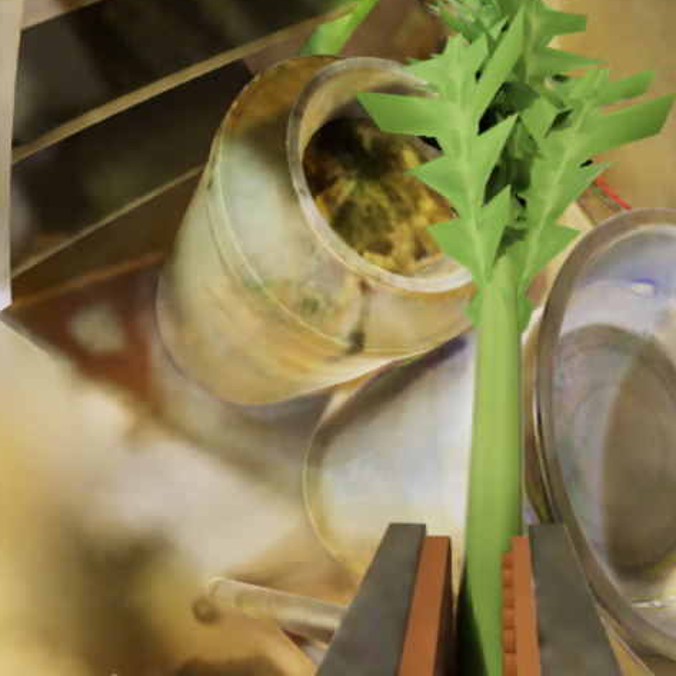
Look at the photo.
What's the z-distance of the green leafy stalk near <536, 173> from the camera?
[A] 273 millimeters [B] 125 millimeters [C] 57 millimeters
B
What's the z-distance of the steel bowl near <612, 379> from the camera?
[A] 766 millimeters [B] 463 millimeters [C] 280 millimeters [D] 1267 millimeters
A
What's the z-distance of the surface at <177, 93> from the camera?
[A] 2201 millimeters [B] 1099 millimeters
B
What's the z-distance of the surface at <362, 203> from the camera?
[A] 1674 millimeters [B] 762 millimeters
B
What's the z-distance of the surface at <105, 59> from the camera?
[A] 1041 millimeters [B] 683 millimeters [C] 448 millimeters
B
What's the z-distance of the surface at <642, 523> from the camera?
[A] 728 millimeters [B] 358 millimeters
A
